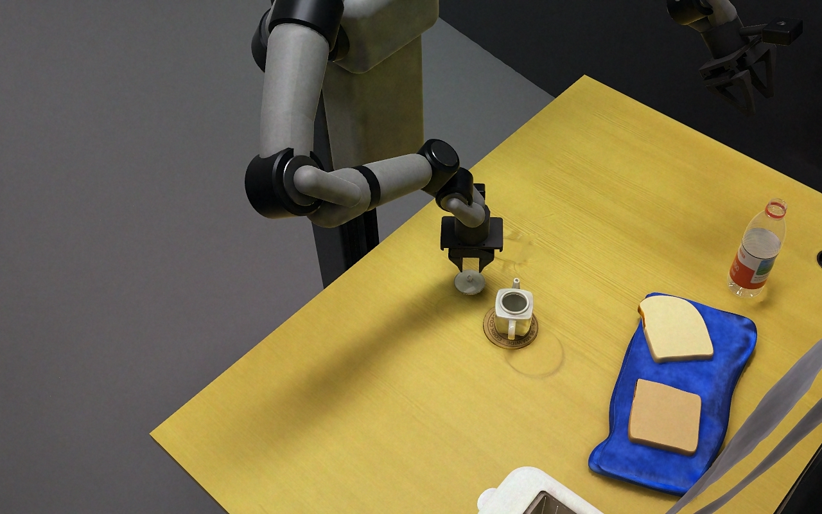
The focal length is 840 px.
the bread slice @ (677, 410) - width: 0.10 m
the gray teapot lid distance to camera: 1.48 m
